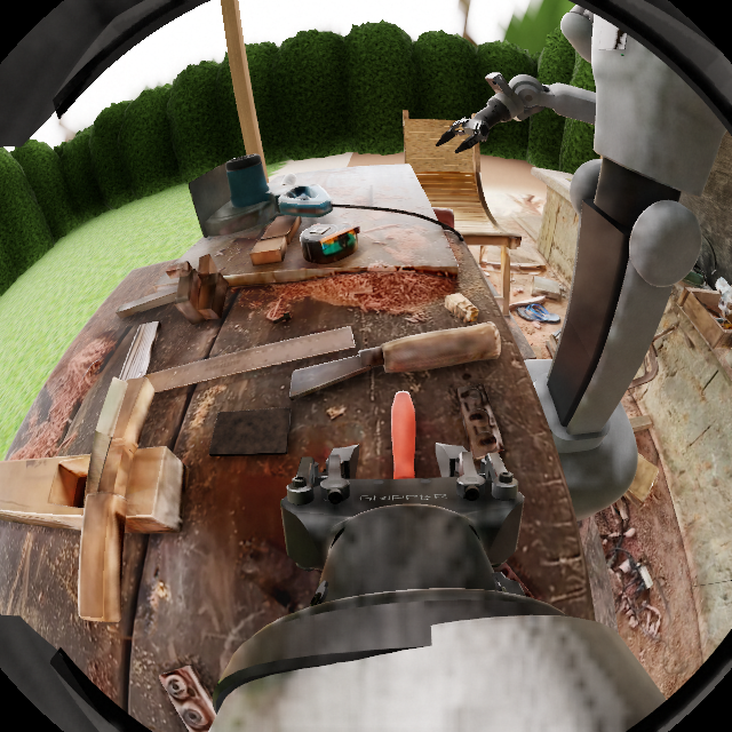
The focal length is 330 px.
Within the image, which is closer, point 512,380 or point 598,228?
point 512,380

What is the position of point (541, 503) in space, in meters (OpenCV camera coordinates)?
(0.150, 0.118, 0.235)

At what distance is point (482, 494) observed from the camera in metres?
0.11

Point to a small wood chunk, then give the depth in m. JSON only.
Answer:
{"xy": [461, 305], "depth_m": 0.394}

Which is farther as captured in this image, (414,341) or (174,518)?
(414,341)

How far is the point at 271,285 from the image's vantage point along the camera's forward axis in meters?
0.49

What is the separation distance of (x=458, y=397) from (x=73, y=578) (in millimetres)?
451

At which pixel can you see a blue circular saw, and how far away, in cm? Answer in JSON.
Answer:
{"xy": [227, 200], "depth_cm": 69.8}

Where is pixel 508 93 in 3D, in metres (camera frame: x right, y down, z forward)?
(0.337, -0.645, 0.531)

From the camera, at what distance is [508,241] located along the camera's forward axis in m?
1.38

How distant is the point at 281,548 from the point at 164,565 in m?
0.12

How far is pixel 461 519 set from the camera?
0.274ft

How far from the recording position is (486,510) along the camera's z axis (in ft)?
0.33

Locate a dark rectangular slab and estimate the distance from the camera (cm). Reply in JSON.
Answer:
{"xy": [254, 439], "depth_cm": 29.6}

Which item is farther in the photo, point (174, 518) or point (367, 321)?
point (367, 321)

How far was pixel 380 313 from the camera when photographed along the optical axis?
419mm

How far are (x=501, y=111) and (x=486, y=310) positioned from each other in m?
0.57

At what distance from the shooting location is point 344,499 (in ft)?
0.38

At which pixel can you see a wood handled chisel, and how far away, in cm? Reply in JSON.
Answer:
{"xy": [463, 344], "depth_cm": 32.2}

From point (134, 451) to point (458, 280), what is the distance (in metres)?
0.46

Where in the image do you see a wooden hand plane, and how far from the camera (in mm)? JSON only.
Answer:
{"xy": [93, 485], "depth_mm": 187}

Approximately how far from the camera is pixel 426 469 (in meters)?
0.27
